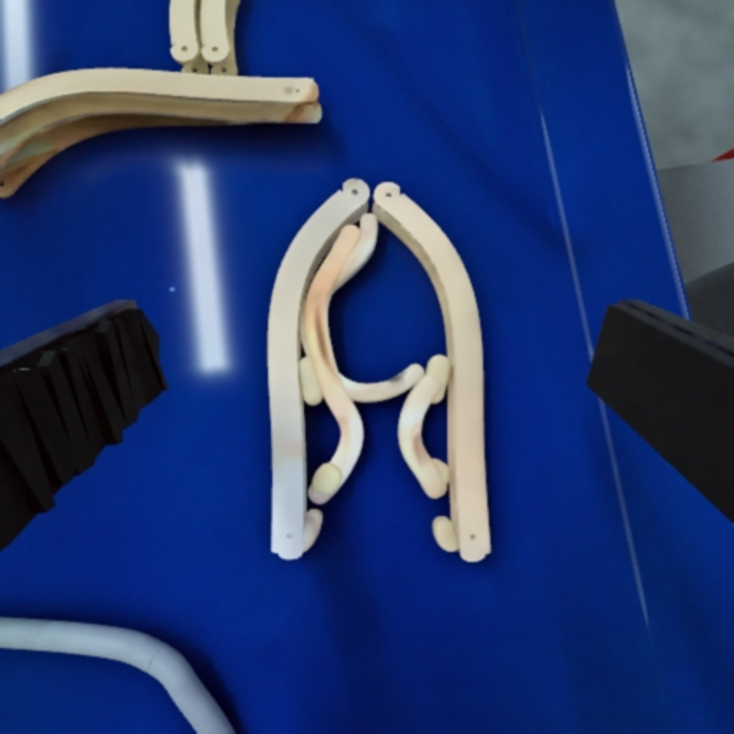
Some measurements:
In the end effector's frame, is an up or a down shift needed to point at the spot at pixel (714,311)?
down
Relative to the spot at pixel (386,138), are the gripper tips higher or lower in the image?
lower
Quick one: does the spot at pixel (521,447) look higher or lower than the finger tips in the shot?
lower
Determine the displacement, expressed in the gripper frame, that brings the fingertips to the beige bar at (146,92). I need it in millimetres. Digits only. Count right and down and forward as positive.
(-76, -59, 80)
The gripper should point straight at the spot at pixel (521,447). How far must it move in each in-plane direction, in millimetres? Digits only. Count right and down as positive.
(51, 51)
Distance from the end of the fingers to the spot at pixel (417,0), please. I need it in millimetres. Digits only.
162
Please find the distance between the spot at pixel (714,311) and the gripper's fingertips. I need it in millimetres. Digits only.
375
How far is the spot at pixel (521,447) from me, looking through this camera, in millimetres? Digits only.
134
